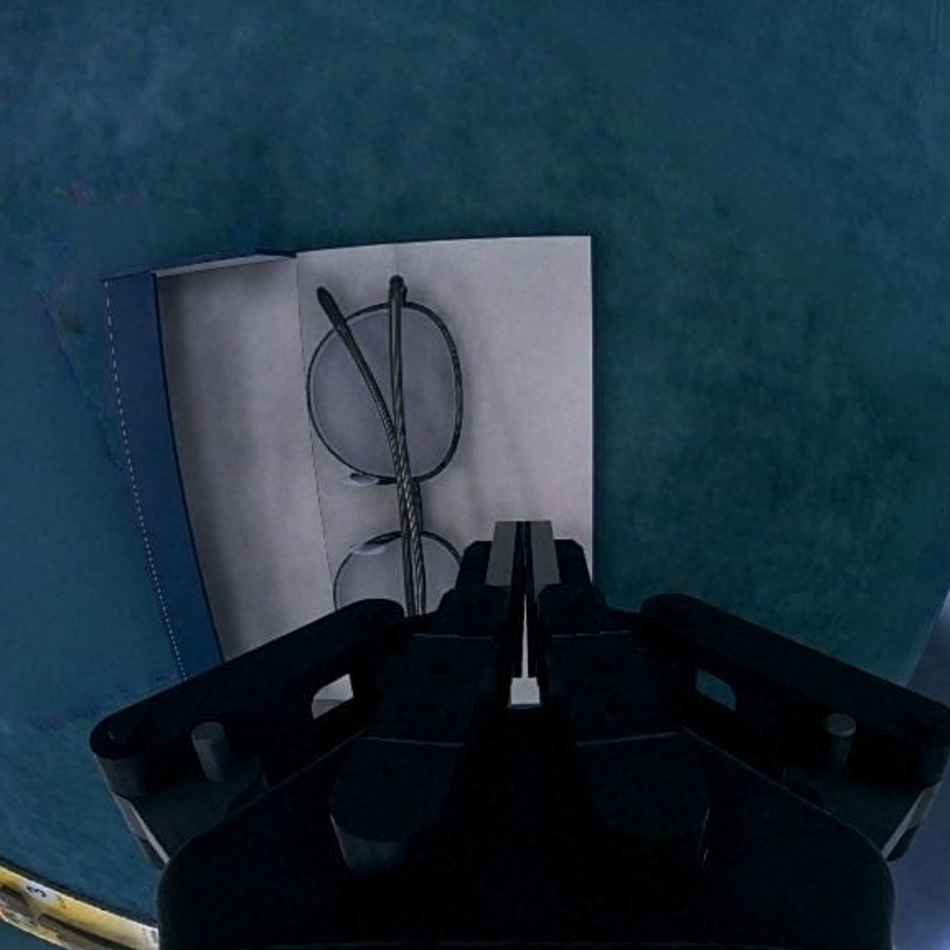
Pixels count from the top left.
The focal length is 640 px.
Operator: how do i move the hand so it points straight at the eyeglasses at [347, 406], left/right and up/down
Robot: Go 5.1 cm left and 3.3 cm up.
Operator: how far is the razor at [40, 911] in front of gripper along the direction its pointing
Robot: The razor at [40, 911]: 2.3 cm.
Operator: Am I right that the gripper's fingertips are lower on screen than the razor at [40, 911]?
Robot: No.
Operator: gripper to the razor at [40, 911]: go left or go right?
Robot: left
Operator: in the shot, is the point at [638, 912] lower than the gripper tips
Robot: Yes.
